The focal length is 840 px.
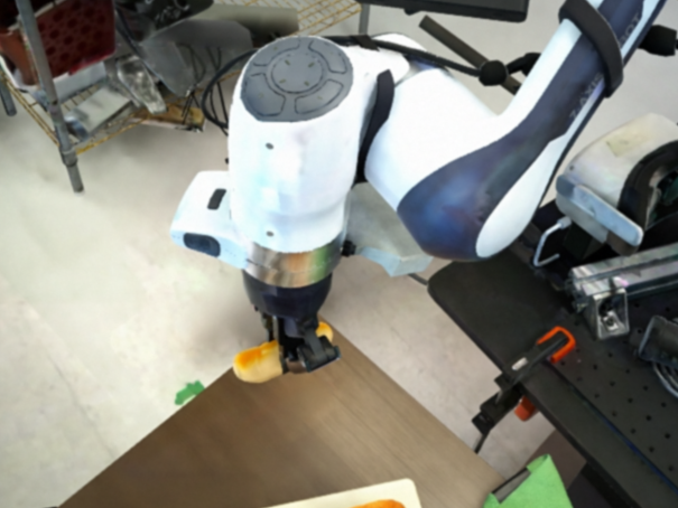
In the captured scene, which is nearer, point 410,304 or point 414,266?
point 414,266

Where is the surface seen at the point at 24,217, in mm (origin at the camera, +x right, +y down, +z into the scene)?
(-718, -83, 1914)

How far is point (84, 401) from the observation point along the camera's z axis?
1.657 m

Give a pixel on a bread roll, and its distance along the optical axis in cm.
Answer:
(263, 364), 77.4 cm

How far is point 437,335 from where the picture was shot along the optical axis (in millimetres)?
1800

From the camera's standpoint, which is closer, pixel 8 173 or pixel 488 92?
pixel 8 173

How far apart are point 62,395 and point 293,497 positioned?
95.8cm

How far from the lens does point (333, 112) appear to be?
504 millimetres

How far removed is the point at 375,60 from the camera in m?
0.550

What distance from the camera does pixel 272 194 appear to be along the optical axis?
544 millimetres

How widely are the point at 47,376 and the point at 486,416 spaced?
3.428 feet

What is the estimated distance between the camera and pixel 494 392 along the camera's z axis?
172.7 cm

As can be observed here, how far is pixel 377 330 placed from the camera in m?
1.796

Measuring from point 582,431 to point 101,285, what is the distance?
1212mm

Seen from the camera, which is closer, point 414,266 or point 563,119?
point 563,119

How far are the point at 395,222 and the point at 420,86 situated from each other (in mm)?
145

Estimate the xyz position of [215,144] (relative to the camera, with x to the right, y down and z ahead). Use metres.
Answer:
(-0.306, -0.272, 2.085)

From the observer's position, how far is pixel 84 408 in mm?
1648
